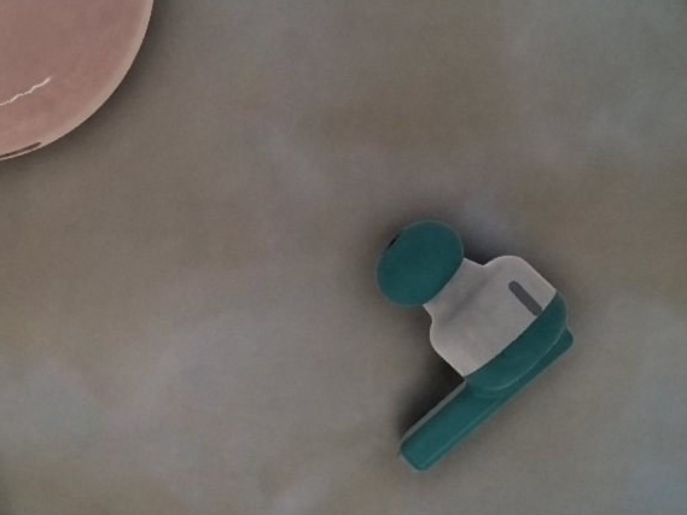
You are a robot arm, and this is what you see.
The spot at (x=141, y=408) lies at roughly 5.3 inches from the camera.
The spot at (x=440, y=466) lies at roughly 5.4 inches from the camera.
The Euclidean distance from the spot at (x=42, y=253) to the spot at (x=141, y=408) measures 1.0 inches.
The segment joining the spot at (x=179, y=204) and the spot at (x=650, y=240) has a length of 2.6 inches.
